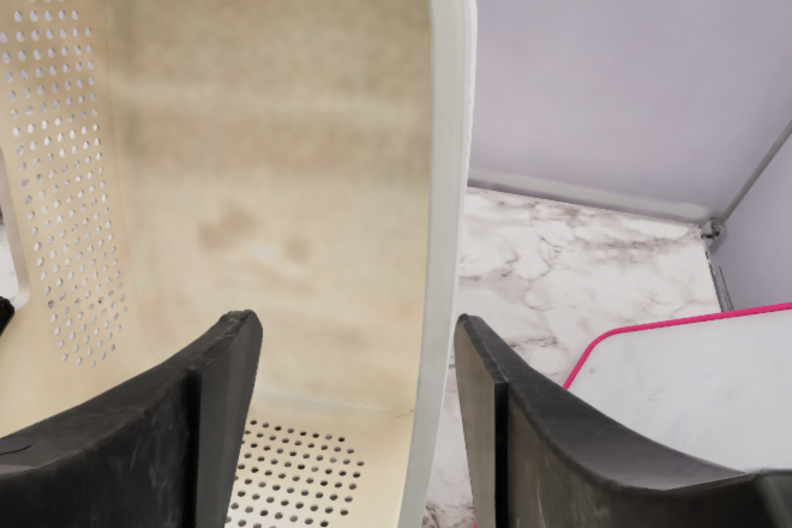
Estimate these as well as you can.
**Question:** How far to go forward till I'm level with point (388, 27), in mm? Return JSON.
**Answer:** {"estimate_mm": 240}

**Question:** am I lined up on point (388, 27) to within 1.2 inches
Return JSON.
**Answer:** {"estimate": false}

